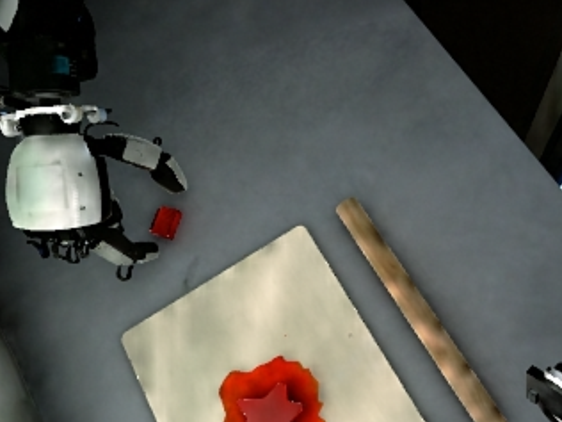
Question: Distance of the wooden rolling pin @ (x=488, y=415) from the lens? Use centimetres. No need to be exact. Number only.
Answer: 53

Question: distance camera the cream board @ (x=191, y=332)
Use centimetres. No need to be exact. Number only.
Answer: 64

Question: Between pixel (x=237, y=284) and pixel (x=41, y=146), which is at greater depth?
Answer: pixel (x=237, y=284)

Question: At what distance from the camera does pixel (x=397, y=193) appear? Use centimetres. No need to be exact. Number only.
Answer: 65

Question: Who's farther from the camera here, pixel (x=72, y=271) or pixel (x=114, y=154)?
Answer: pixel (x=72, y=271)

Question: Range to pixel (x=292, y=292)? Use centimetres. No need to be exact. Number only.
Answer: 63

